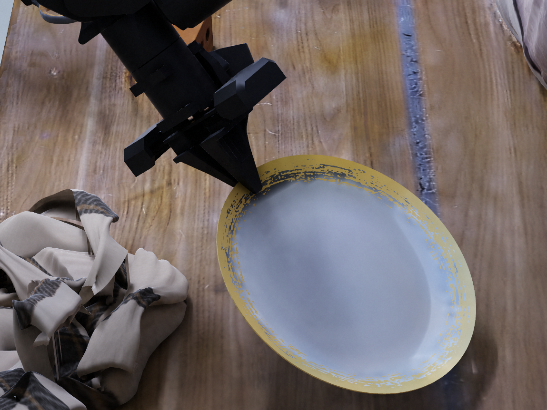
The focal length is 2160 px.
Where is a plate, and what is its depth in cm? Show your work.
Pixel: (362, 281)
Edges: (232, 189), (459, 359)
Size in pixels = √((459 − 232)² + (359 − 189)²) = 284 px
Actual size ≈ 25.8 cm
Depth = focal length × actual size ÷ size in pixels = 2160 × 25.8 ÷ 284 = 196.2 cm
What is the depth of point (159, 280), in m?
2.06
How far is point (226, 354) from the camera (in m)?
2.03
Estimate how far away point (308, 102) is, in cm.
238.0
